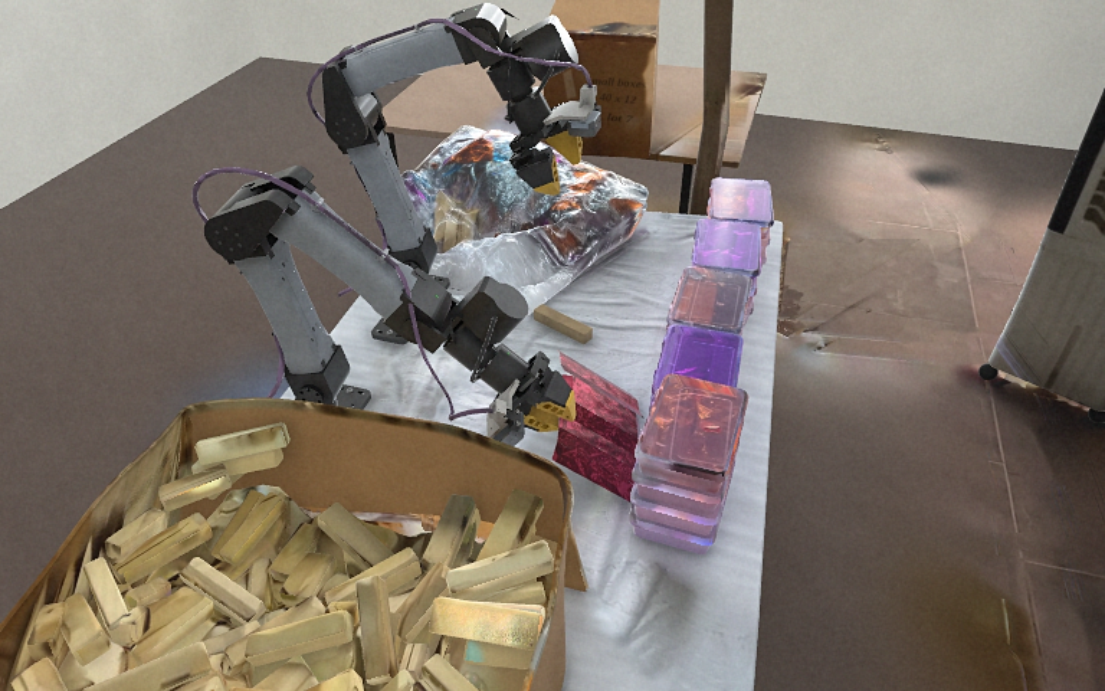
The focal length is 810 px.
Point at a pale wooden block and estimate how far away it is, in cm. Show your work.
Location: (461, 585)
Endpoints: (449, 588), (552, 554)
Size in pixels = sqrt((552 - 449)**2 + (588 - 554)**2) = 108 px
Real size ~ 11.3 cm
Distance = focal length * real size / size in pixels = 810 * 11.3 / 108 = 84.8 cm
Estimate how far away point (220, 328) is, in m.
2.613
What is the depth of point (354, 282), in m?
1.026
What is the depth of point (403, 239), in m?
1.355
